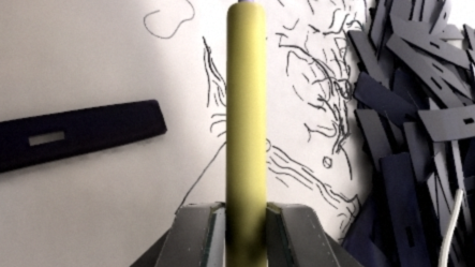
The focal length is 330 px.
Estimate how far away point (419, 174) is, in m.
0.206
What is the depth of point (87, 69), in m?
0.142
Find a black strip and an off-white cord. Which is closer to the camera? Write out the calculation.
Black strip: at (6, 146), depth: about 11.8 cm
Off-white cord: at (449, 227), depth: about 18.1 cm
Compare the depths: 11.8 < 18.1
Answer: black strip
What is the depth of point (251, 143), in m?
0.093
